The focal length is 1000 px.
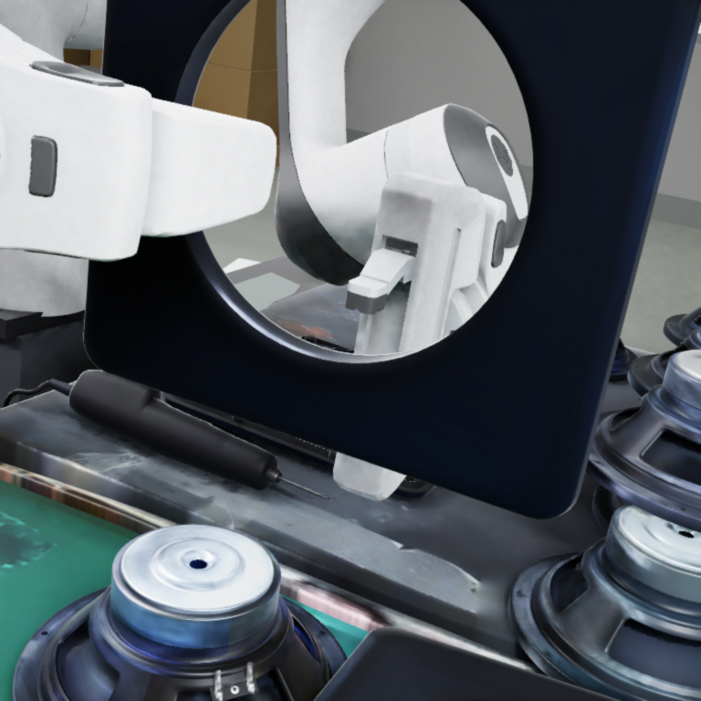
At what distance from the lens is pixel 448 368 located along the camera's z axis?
456 mm

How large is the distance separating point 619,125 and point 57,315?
824 millimetres

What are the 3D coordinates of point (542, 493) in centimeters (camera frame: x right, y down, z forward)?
(8.7, 6.5, 45.5)

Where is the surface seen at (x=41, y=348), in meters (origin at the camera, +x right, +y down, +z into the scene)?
(-0.337, -0.002, 1.094)

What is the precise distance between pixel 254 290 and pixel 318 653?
0.785 meters

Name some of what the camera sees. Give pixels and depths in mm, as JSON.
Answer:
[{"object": "black electric screwdriver", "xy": [121, 401], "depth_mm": 863}]

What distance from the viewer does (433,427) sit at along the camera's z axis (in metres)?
0.468

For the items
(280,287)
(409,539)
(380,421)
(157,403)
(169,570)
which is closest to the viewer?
(380,421)

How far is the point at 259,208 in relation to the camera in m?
0.431

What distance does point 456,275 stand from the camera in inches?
24.41

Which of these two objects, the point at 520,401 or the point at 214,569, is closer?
the point at 520,401

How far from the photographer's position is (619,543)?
673mm

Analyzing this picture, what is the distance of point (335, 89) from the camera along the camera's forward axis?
786 millimetres

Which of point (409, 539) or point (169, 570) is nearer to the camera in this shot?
point (169, 570)

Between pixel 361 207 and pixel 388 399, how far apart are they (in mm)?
268

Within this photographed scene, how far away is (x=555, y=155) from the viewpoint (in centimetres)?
41.3

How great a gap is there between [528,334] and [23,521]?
1.621ft

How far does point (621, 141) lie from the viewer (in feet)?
1.322
